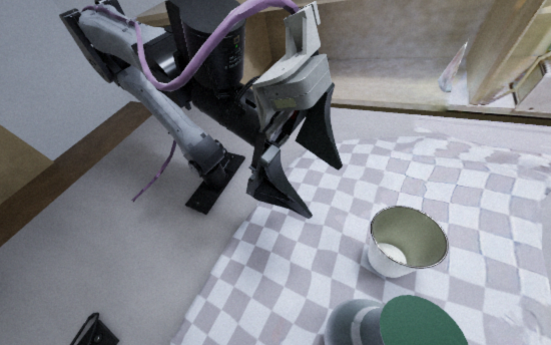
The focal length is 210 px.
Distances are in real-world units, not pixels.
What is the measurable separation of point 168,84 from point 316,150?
21.1 centimetres

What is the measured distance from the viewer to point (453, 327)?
93 mm

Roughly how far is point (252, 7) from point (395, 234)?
0.354 metres

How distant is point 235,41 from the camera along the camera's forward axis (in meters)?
0.183

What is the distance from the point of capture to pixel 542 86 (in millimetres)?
489

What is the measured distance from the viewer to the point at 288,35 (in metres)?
0.170

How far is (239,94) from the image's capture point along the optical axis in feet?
0.684

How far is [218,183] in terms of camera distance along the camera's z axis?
1.810ft

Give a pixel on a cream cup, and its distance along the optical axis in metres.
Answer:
(407, 229), 0.323 metres

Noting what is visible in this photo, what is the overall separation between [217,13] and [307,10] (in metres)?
0.079

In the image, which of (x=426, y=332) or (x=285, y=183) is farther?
(x=285, y=183)

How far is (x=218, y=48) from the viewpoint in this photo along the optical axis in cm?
18.0

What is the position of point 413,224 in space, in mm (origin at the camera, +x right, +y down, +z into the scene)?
(192, 73, 311)

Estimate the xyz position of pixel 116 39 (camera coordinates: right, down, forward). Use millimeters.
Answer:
(-229, -191, 283)

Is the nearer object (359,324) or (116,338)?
(359,324)

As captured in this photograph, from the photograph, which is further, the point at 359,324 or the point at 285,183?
the point at 285,183

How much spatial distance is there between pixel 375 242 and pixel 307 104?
8.13 inches

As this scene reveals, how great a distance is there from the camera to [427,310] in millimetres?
98
